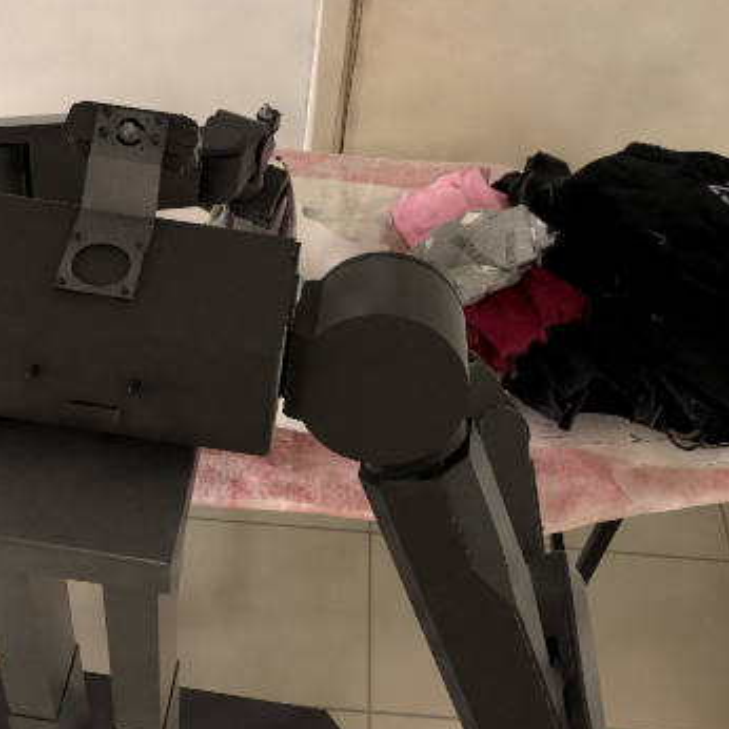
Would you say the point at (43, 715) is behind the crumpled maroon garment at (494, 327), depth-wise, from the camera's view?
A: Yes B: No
B
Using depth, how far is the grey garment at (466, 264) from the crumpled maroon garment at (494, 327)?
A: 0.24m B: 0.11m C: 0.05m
B
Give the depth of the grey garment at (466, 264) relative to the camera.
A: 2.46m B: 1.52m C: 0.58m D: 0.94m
B
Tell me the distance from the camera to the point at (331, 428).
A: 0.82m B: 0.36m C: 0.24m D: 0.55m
A
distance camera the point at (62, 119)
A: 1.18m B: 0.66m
A
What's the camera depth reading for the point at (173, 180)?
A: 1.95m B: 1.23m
B
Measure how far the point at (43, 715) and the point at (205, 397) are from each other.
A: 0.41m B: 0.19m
A
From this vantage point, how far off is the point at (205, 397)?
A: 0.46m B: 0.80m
B
